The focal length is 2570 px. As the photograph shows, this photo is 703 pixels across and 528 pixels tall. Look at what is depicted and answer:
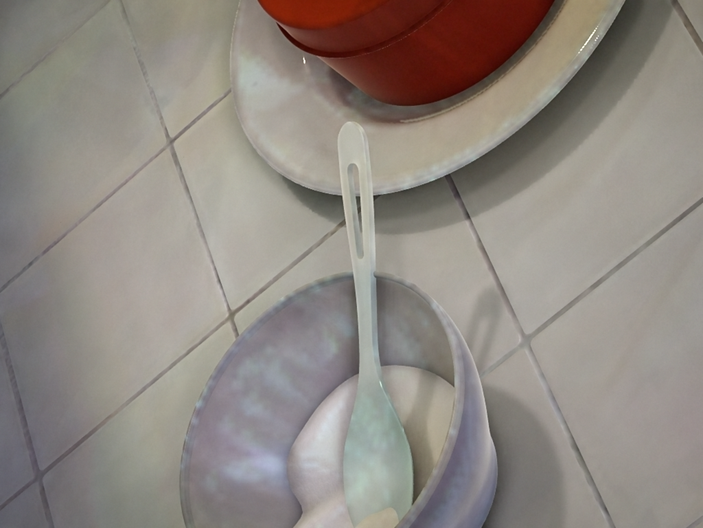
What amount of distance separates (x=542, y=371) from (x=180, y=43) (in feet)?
0.993

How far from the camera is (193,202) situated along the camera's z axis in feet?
3.602

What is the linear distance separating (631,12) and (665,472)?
19.9 centimetres

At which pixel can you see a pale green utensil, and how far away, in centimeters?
[369, 433], 92.1 centimeters

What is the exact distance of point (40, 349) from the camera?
3.674 ft

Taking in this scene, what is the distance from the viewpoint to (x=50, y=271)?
1.140m

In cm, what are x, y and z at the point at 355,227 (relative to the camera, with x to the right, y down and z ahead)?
(0.1, -1.3, 91.6)

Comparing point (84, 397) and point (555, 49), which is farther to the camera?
point (84, 397)

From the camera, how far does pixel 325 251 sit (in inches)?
40.55

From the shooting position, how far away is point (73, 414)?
1085 mm

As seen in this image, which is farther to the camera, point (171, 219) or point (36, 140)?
point (36, 140)

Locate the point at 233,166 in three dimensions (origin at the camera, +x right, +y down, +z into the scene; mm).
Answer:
(-50, -42, 1091)

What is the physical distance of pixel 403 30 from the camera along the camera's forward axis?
975 millimetres

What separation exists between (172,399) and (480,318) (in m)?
0.155

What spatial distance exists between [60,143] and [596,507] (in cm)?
39.2

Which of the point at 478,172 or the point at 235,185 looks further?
the point at 235,185

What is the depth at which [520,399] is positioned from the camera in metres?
0.928

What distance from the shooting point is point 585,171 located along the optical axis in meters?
0.958
